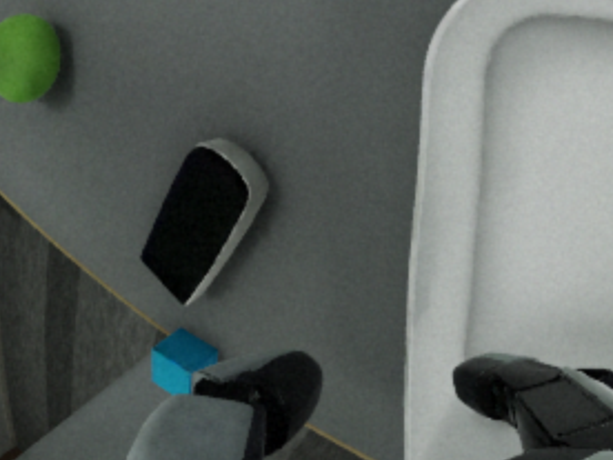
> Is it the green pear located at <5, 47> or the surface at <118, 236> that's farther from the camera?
The surface at <118, 236>.
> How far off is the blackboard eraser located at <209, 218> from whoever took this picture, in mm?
303 mm.
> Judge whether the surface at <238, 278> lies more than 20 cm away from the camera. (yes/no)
Yes.
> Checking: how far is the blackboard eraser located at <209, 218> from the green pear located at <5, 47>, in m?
0.215 m.
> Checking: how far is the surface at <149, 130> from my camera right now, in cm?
34.1 cm.
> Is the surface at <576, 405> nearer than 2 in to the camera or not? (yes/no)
No.
